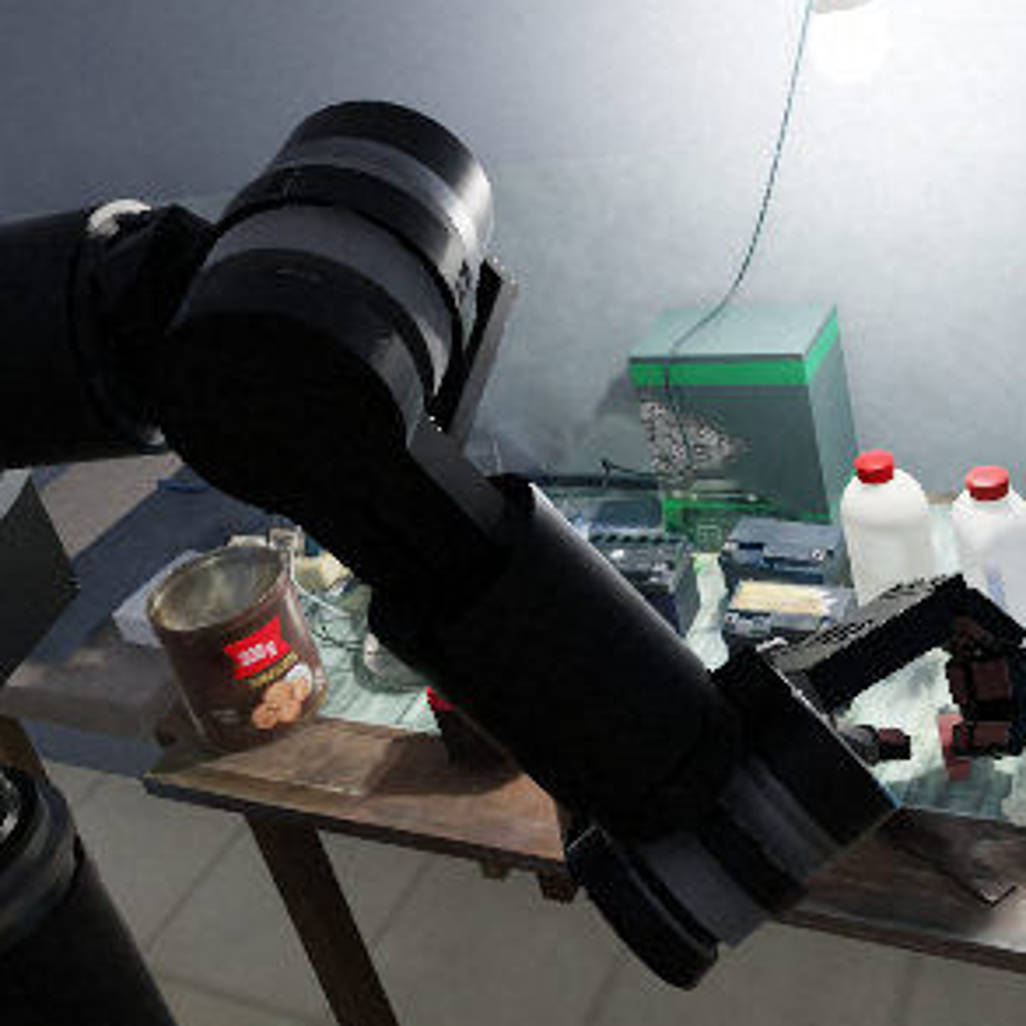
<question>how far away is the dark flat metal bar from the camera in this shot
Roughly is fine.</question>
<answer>About 111 cm.</answer>
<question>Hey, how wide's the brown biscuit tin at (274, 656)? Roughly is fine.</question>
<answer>About 15 cm.</answer>
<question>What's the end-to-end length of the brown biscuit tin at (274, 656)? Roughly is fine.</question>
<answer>About 23 cm.</answer>
